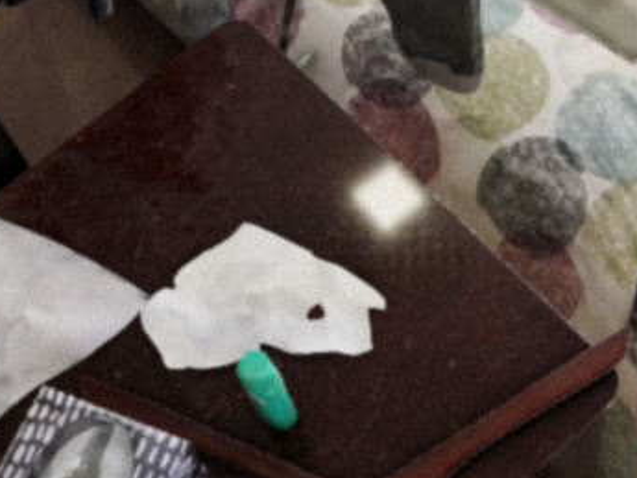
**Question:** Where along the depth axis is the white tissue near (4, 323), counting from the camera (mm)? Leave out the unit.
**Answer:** 1144

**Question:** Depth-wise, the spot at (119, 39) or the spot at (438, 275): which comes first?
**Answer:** spot at (438, 275)

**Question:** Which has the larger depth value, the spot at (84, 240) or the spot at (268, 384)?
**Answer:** spot at (84, 240)

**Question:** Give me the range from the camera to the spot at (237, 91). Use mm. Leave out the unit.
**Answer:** 1232

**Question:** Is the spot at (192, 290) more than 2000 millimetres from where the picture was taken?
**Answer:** no

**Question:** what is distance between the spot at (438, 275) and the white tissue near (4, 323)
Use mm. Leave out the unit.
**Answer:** 347

